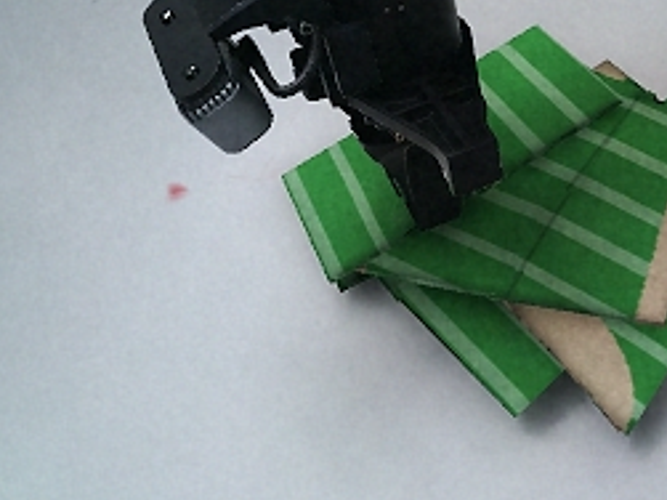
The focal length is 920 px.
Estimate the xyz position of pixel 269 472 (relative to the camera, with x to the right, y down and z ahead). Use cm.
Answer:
(-2.6, 9.8, 43.1)

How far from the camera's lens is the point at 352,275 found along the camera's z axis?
0.463 meters

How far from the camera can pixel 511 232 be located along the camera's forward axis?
1.379ft

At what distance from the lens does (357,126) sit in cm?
38.2

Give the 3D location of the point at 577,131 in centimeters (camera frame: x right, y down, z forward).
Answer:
(11.9, -5.8, 43.6)

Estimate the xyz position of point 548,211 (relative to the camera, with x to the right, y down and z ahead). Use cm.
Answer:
(9.9, -1.7, 41.7)

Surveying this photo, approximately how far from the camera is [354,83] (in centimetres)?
35.5

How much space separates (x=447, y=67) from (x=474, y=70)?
0.011 m

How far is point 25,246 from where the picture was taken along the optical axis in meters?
0.526

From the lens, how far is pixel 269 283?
47.9 centimetres

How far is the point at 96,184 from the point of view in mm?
535

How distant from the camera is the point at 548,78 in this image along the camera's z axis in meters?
0.459

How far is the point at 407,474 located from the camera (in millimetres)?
414
